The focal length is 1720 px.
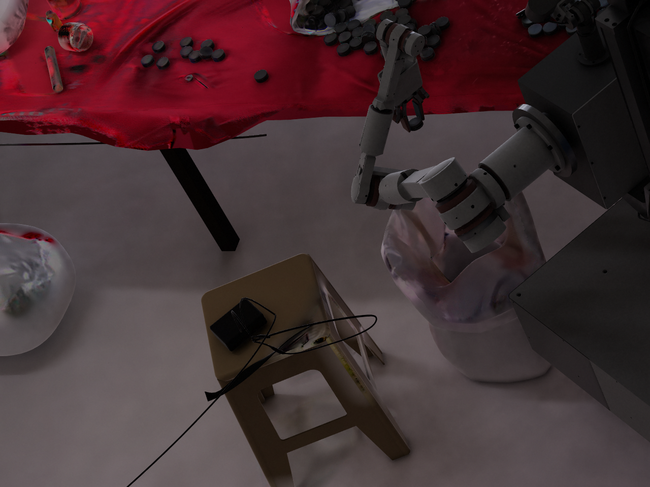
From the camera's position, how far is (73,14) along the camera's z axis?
454.4cm

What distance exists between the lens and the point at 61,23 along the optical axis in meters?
4.529

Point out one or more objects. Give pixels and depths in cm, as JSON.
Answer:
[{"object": "tan plastic stool", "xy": [254, 427], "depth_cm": 401.2}, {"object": "short cylinder", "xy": [72, 33], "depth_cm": 438.0}]

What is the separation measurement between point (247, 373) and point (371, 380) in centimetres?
40.0

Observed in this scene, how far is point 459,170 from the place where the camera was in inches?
127.81

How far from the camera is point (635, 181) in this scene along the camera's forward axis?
11.149 feet

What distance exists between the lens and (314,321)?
390.1 cm

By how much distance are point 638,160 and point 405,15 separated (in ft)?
2.812

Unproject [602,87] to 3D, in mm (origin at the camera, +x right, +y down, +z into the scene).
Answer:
(519, -294, 3223)

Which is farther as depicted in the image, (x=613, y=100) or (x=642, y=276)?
(x=642, y=276)

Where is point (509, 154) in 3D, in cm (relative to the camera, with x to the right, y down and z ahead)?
(35.0, -16.9, 326.5)

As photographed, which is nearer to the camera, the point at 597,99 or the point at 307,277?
the point at 597,99

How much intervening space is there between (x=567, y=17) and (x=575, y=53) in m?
0.137

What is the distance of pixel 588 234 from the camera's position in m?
3.869

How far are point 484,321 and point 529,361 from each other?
0.211m

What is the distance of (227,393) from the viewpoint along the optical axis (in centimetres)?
392.8

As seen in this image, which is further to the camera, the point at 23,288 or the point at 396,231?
the point at 23,288

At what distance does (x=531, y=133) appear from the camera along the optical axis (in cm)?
327.9
